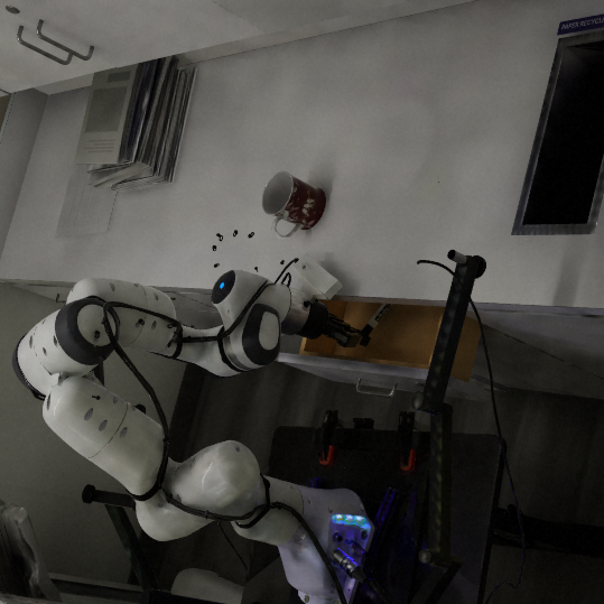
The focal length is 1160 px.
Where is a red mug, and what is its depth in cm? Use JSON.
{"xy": [310, 206], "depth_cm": 228.9}
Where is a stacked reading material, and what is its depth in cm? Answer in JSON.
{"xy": [155, 133], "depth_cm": 276.1}
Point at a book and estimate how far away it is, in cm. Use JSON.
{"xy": [110, 120], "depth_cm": 278.1}
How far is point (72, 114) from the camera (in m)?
3.303
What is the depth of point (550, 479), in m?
2.778
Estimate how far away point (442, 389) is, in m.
1.734
